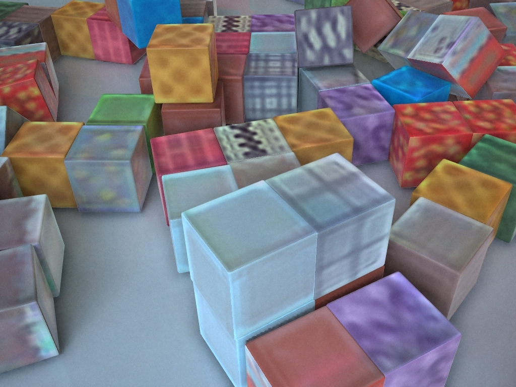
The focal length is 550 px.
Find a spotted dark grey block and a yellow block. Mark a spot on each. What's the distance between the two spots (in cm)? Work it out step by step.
Spotted dark grey block: at (314, 48), depth ≈ 19.5 cm
Yellow block: at (191, 81), depth ≈ 18.0 cm
Gap in the image plane ≈ 4.5 cm
Depth gap = 19.5 - 18.0 = 1.5 cm
Distance = sqrt(gap in the image plane^2 + depth gap^2) = sqrt(4.5^2 + 1.5^2) = 4.7 cm
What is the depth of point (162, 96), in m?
0.183
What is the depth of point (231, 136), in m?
0.168
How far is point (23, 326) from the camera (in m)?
0.122
